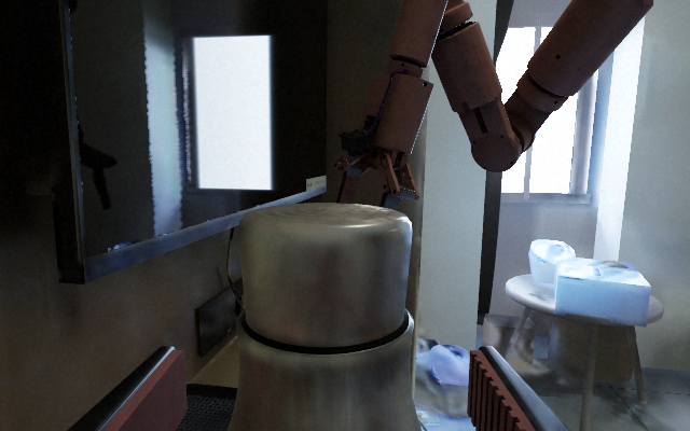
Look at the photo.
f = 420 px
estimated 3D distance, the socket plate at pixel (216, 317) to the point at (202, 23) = 53 centimeters
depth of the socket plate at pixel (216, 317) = 82 centimeters
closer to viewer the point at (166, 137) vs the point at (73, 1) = the point at (73, 1)
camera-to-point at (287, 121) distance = 89 centimeters
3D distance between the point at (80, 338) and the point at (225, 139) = 31 centimeters
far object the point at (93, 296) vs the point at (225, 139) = the point at (225, 139)
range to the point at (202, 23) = 53 centimeters
